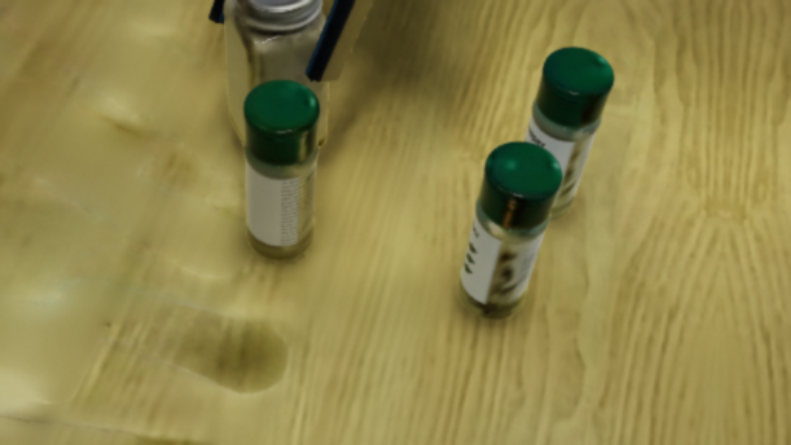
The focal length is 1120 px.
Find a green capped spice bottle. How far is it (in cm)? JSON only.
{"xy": [271, 209], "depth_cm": 54.5}
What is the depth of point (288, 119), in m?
0.506
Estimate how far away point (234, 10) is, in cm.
54.2
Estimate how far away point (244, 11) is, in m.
0.525
